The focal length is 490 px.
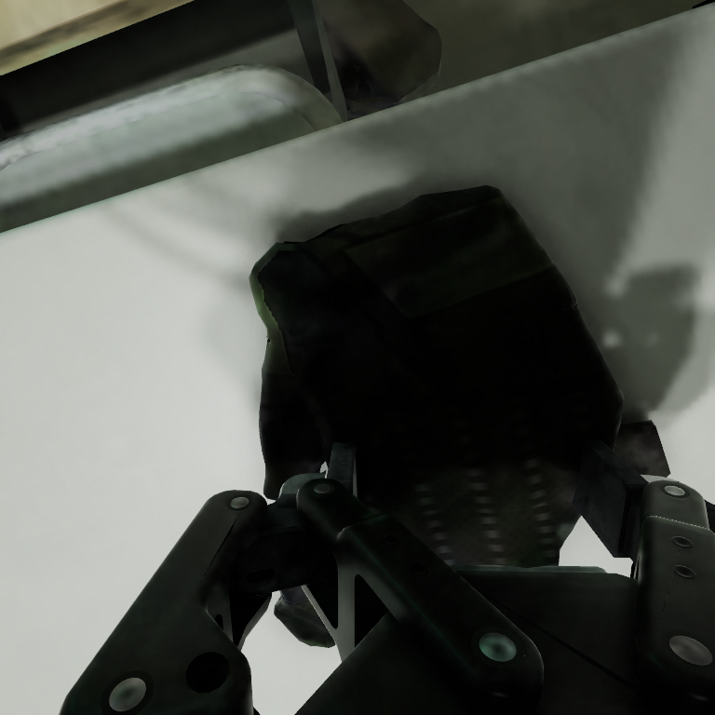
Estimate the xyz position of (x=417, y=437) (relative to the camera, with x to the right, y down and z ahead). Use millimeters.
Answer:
(18, 24, 147)

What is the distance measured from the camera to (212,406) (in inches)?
6.94

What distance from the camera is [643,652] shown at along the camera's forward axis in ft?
0.22

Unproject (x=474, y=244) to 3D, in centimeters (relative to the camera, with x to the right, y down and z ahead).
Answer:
(3.2, -3.1, 13.3)

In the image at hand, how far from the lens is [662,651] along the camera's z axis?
0.216 ft

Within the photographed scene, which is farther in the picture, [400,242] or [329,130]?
[329,130]

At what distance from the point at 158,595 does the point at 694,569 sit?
0.09 metres

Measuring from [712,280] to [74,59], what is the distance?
1.15 m

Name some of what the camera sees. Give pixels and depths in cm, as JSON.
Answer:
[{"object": "rounded grey container", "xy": [220, 80], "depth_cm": 39.3}]

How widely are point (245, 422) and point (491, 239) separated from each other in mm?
104

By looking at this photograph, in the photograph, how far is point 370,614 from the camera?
0.311 feet

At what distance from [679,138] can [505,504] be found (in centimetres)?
12.6

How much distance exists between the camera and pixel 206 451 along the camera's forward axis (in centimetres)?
18.0

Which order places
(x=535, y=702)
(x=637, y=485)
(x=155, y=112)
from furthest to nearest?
(x=155, y=112) → (x=637, y=485) → (x=535, y=702)

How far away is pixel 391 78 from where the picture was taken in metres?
0.41

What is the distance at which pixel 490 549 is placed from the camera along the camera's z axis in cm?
16.2

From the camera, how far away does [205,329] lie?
17.0cm

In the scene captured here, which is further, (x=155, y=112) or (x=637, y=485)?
(x=155, y=112)
